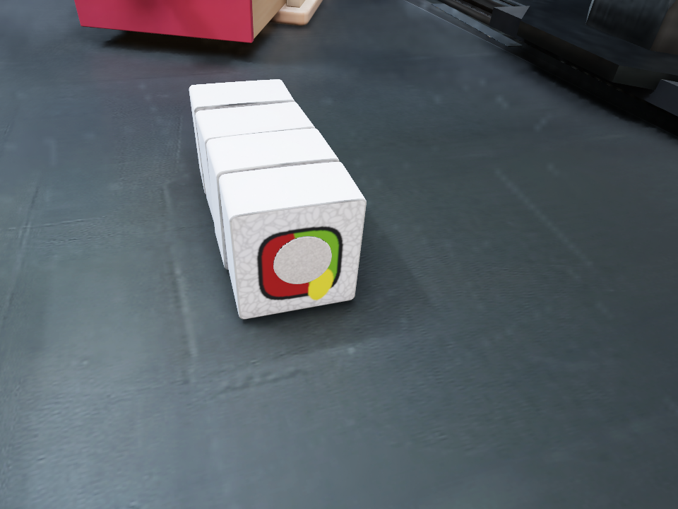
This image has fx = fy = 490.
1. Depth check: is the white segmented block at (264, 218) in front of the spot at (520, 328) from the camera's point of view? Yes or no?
Yes
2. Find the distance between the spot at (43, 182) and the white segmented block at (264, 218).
Estimated: 12.4 centimeters.
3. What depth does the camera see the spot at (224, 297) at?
15.2 centimeters from the camera.
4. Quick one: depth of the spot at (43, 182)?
19.5 centimeters or so.
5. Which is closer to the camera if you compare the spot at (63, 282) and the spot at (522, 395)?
The spot at (522, 395), I think.
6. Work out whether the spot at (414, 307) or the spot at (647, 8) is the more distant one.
Probably the spot at (647, 8).
